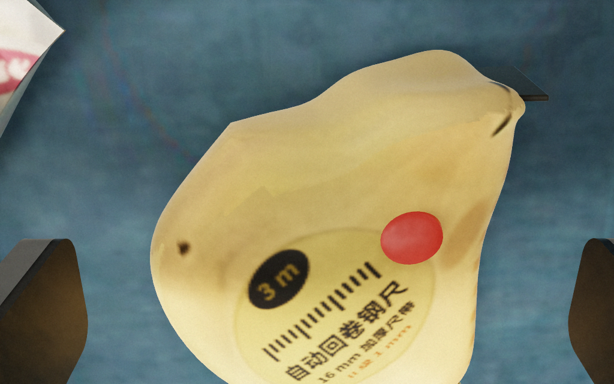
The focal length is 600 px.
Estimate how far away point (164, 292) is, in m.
0.116
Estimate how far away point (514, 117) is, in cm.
9.9
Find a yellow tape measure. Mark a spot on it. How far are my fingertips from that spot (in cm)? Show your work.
Where the fingertips would meet: at (327, 266), depth ≈ 10.9 cm
Yellow tape measure: at (314, 292), depth ≈ 10.8 cm
Ahead = object depth - fingertip depth = 10.8 - 10.9 = -0.1 cm
Right of the fingertips ≈ -0.2 cm
Down from the fingertips ≈ 0.5 cm
Straight-line distance = sqrt(ahead^2 + right^2 + down^2) = sqrt((-0.1)^2 + (-0.2)^2 + 0.5^2) = 0.5 cm
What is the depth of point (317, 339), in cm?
11.3
